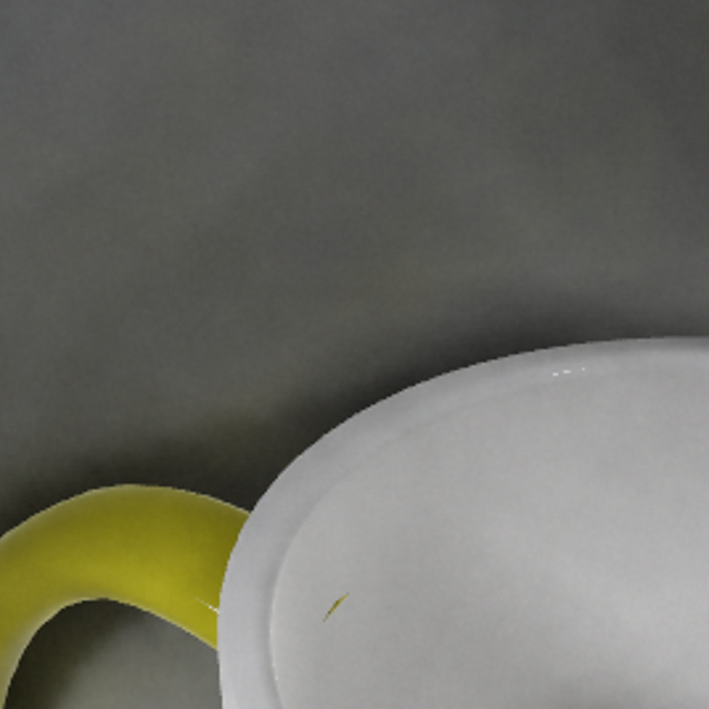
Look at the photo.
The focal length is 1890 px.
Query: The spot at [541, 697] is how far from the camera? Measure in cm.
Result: ~17.5 cm
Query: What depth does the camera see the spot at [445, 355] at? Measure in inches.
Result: ~6.6 in
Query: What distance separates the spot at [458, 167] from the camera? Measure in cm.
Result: ~15.9 cm
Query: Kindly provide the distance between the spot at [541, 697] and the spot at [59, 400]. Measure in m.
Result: ~0.051 m
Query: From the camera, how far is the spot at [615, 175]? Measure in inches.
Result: ~6.3 in
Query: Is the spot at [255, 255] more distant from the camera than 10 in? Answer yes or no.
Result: no
